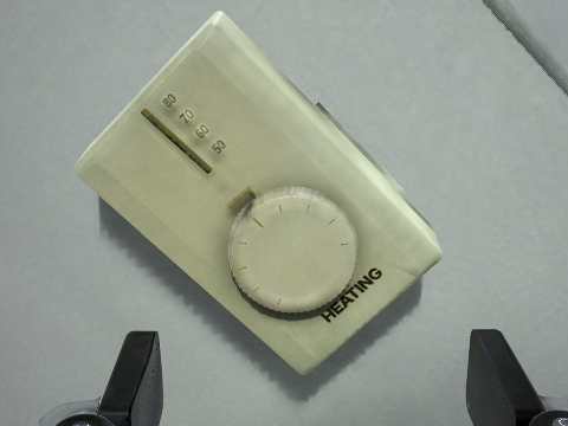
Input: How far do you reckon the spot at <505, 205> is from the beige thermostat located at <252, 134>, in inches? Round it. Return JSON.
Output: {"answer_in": 4}
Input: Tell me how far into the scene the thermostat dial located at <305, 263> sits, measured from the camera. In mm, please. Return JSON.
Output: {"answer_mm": 257}
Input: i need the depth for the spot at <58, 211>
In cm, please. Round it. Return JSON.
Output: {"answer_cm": 30}
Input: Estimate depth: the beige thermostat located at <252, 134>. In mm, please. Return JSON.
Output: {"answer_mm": 249}
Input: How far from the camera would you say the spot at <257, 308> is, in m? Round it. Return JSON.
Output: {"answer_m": 0.27}
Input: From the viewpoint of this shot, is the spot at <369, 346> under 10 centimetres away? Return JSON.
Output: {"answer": false}
